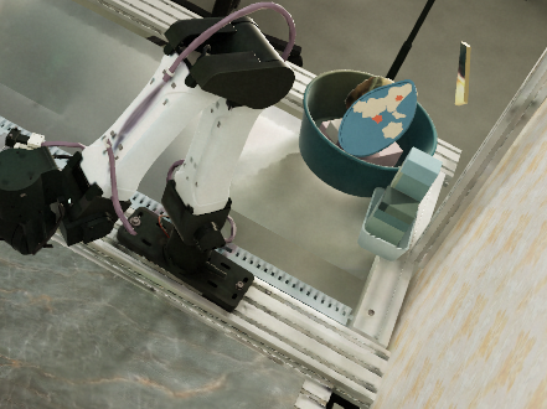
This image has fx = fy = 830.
In reality, the blue oval lid is 14 cm wide.
In reality, the tall rectangular block @ (409, 182) is 5 cm wide.
